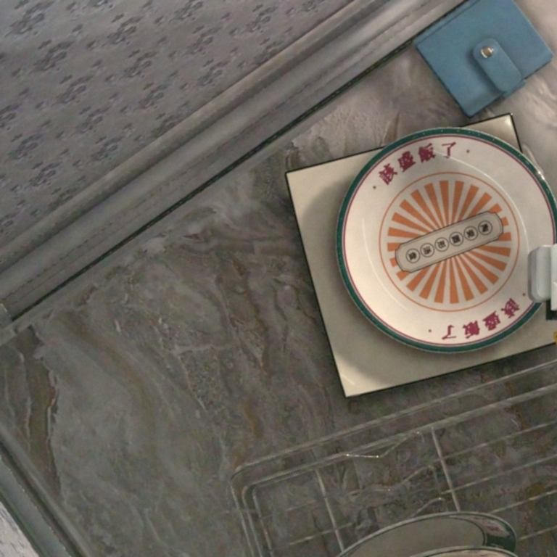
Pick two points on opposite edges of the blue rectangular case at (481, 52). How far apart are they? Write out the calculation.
True size ~ 9.8 cm
Edges: (440, 83), (527, 19)
Size in the image = sqrt((527 - 440)**2 + (83 - 19)**2) = 108 px
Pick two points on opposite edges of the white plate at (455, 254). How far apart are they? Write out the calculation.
True size ~ 20.1 cm
Edges: (411, 346), (482, 132)
Size in the image = sqrt((482 - 411)**2 + (346 - 132)**2) = 225 px
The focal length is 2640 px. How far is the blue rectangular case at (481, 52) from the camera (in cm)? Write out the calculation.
Depth = focal length * true size / size in the image = 2640 * 9.8 / 108 = 239.6 cm
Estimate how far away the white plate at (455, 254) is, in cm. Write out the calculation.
Depth = focal length * true size / size in the image = 2640 * 20.1 / 225 = 235.8 cm
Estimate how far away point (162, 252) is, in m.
2.383
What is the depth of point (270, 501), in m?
2.355
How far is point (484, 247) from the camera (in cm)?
236.4
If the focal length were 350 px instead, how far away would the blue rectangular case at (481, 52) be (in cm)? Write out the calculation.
Depth = focal length * true size / size in the image = 350 * 9.8 / 108 = 31.8 cm
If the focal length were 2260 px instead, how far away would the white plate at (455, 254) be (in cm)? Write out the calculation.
Depth = focal length * true size / size in the image = 2260 * 20.1 / 225 = 201.9 cm
